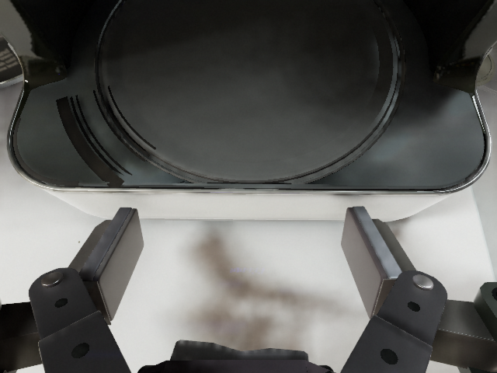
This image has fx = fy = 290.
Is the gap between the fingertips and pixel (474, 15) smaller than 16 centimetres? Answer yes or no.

yes

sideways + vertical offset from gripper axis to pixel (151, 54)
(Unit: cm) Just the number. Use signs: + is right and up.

[-4.4, 6.2]

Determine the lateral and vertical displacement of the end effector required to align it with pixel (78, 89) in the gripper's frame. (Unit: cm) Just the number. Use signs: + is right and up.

[-7.4, 4.9]

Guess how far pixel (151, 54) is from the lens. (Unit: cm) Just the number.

13.9

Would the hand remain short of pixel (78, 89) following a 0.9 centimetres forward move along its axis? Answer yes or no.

yes

